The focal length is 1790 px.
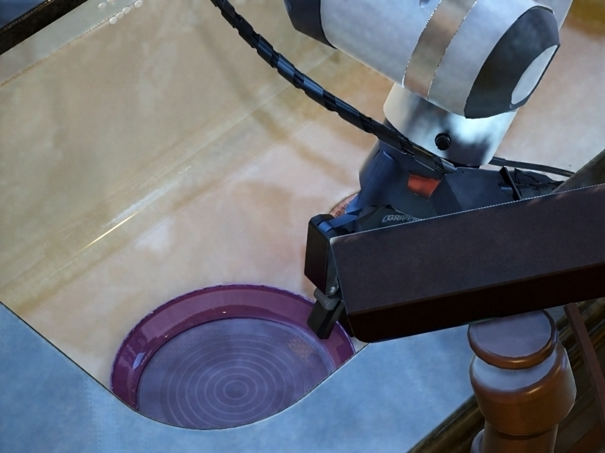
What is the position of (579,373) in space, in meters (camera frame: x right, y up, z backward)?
(0.177, -0.094, -1.141)

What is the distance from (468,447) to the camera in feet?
3.432

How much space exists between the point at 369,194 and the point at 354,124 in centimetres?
8.3

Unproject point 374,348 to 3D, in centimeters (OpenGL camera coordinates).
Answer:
(4.4, -7.4, -108.4)

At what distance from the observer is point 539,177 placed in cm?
129.2

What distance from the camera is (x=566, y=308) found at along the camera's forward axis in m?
0.689

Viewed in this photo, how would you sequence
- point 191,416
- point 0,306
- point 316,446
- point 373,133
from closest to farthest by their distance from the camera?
point 316,446 → point 0,306 → point 373,133 → point 191,416

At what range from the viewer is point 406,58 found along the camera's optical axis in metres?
1.158

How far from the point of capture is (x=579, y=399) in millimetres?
1157

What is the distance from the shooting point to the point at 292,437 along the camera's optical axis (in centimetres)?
104.1

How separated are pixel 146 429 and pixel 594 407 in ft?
1.044

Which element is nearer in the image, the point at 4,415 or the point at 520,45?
the point at 4,415

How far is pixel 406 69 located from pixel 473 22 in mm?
56

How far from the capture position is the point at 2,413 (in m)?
1.066

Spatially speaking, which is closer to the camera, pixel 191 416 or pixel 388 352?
pixel 388 352

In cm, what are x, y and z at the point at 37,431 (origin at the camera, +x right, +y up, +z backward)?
(-15.7, -12.1, -105.5)

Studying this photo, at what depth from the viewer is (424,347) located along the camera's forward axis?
1.083 meters

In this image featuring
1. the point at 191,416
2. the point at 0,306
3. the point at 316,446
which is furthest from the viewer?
the point at 191,416

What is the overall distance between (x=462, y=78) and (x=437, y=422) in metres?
0.235

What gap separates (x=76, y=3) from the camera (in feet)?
4.463

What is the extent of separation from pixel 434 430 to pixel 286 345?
35.2 centimetres

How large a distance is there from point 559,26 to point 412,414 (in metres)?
0.341

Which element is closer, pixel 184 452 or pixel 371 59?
pixel 184 452
